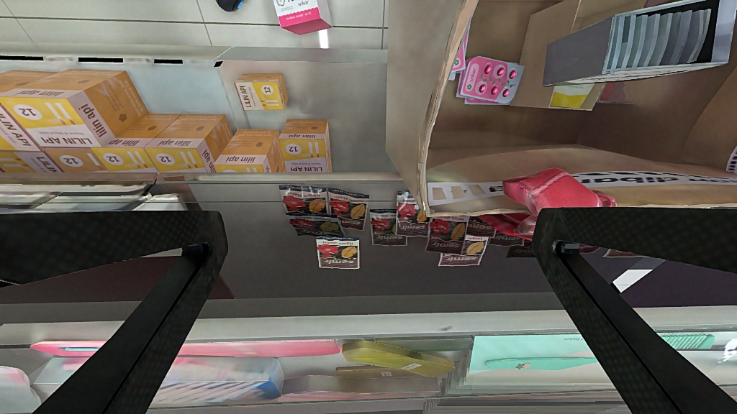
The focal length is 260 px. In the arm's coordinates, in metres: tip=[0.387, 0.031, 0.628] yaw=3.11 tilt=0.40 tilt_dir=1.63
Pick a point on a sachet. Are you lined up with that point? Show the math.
Sachet: pixel (307, 228)
Spot straight below the gripper: (359, 2)
Gap right in the image ≈ -0.099 m
Gap up in the image ≈ -0.268 m
Image right, in the arm's axes = (cos(yaw), sin(yaw)) = (cos(3.11), sin(3.11)) = (-1.000, 0.032)
Image up, in the arm's axes = (-sin(yaw), cos(yaw)) = (-0.032, -1.000)
Move = gap right * image right + gap up * image up = -0.099 * (-1.000, 0.032) + (-0.268) * (-0.032, -1.000) = (0.108, 0.265) m
New position = tip + move = (0.387, 0.031) + (0.108, 0.265) = (0.495, 0.296) m
Distance to move = sqrt(0.108^2 + 0.265^2) = 0.286 m
Lined up (within 0.02 m)? 0.286 >= 0.02, so no
